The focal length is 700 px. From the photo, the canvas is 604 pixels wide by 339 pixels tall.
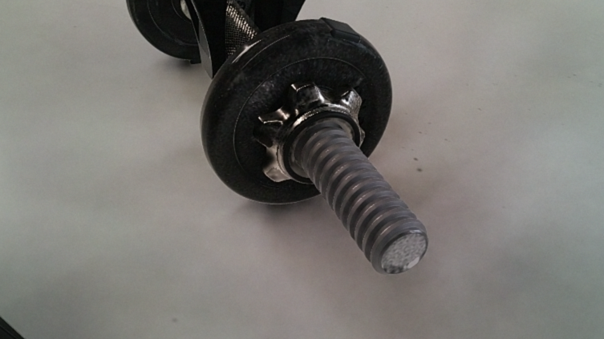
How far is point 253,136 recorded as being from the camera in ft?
1.03

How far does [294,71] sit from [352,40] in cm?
2.9

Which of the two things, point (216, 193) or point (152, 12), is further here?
point (152, 12)

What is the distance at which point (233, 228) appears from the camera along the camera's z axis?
33.5cm

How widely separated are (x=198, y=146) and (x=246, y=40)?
0.214 ft

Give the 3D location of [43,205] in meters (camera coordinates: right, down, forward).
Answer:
(-0.124, 0.017, 0.339)

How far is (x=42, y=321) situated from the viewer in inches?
11.13

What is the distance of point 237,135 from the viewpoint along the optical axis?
31.1 centimetres

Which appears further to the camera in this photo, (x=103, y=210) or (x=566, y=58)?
(x=566, y=58)

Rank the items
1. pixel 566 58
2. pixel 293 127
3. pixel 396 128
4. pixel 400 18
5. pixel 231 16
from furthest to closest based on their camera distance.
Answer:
pixel 400 18 → pixel 566 58 → pixel 396 128 → pixel 231 16 → pixel 293 127

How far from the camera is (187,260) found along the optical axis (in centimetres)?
31.5

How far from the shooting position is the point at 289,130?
0.980 ft

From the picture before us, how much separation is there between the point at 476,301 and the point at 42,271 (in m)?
0.19

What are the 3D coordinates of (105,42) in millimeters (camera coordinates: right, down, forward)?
(-133, -86, 475)

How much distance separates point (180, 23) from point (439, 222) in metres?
0.21

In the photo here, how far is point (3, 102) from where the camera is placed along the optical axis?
0.41 meters

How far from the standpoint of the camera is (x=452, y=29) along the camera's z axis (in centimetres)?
52.8
